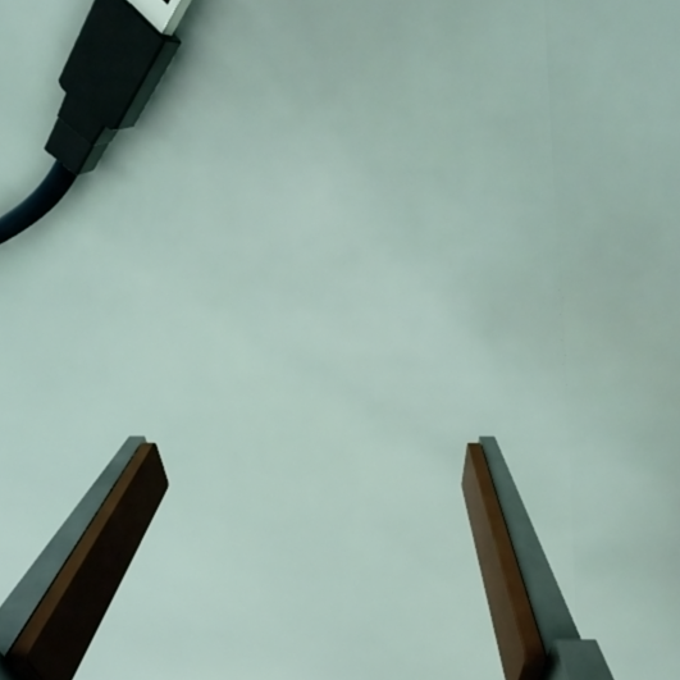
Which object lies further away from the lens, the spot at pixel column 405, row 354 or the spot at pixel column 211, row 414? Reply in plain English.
Measured from the camera, the farther of the spot at pixel column 405, row 354 and the spot at pixel column 211, row 414 is the spot at pixel column 211, row 414.
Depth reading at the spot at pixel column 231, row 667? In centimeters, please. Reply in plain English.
In camera coordinates, the spot at pixel column 231, row 667 has a depth of 28.9cm.
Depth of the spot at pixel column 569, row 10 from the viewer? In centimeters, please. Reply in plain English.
The camera is separated from the spot at pixel column 569, row 10 by 9.6cm.
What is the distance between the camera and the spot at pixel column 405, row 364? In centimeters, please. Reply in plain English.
The depth of the spot at pixel column 405, row 364 is 15.1cm.
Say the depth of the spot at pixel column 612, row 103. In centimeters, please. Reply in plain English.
The depth of the spot at pixel column 612, row 103 is 10.4cm.
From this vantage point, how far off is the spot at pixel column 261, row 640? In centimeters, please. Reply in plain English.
The spot at pixel column 261, row 640 sits 26.6cm from the camera.
